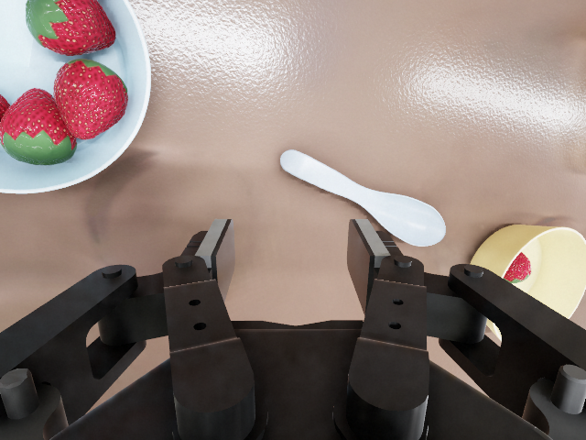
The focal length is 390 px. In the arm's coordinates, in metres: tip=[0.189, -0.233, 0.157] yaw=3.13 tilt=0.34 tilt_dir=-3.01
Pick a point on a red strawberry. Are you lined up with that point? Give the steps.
Red strawberry: pixel (35, 109)
Going straight down, the gripper lands at: (227, 183)
Gap right in the image ≈ -0.100 m
Gap up in the image ≈ 0.050 m
Image right, in the arm's axes = (cos(yaw), sin(yaw)) = (cos(3.13), sin(3.13)) = (-1.000, 0.012)
Image up, in the arm's axes = (-sin(yaw), cos(yaw)) = (-0.012, -1.000)
Move = gap right × image right + gap up × image up = -0.100 × (-1.000, 0.012) + 0.050 × (-0.012, -1.000) = (0.099, -0.051) m
New position = tip + move = (0.189, -0.233) + (0.099, -0.051) = (0.288, -0.284) m
Distance to move = √(0.099² + (-0.051)²) = 0.111 m
Lined up (within 0.02 m)? 0.111 ≥ 0.02, so no
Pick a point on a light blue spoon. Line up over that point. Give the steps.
Light blue spoon: pixel (399, 219)
Going straight down, the gripper lands at: (227, 183)
Gap right in the image ≈ 0.140 m
Gap up in the image ≈ -0.038 m
Image right, in the arm's axes = (cos(yaw), sin(yaw)) = (cos(3.13), sin(3.13)) = (-1.000, 0.012)
Image up, in the arm's axes = (-sin(yaw), cos(yaw)) = (-0.012, -1.000)
Move = gap right × image right + gap up × image up = 0.140 × (-1.000, 0.012) + (-0.038) × (-0.012, -1.000) = (-0.140, 0.040) m
New position = tip + move = (0.189, -0.233) + (-0.140, 0.040) = (0.049, -0.193) m
Distance to move = √((-0.140)² + 0.040²) = 0.146 m
Lined up already (within 0.02 m)? 0.146 ≥ 0.02, so no
